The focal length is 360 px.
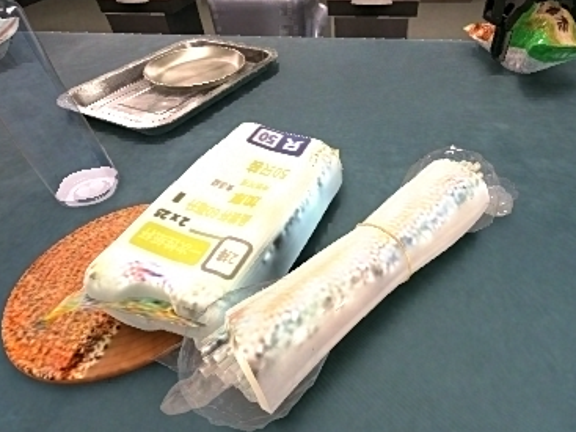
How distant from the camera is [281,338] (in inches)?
6.18

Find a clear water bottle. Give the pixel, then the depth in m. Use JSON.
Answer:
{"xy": [52, 131], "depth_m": 0.303}

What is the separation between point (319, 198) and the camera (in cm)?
26.3

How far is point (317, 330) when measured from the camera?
166 millimetres

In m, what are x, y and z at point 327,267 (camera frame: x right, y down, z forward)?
(0.022, 0.028, 0.185)

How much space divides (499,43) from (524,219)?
0.944 ft

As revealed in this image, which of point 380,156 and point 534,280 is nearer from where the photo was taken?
point 534,280

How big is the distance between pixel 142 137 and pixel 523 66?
463 mm

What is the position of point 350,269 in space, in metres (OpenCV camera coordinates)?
(0.035, 0.029, 0.184)

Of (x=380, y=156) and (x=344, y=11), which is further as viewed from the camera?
(x=344, y=11)

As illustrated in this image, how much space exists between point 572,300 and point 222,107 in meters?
0.415

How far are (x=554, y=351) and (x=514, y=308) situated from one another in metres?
0.033

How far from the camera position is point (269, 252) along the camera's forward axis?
8.54 inches

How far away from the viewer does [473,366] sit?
7.32 inches

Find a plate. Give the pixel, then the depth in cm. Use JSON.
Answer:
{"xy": [195, 68], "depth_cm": 56.8}

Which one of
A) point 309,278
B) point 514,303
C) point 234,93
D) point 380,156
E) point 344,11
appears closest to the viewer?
point 309,278

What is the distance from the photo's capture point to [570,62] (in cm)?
46.7

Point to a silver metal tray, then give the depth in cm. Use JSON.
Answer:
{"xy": [109, 95], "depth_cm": 52.7}

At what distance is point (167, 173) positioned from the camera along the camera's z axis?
0.375m

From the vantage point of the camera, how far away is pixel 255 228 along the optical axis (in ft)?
0.725
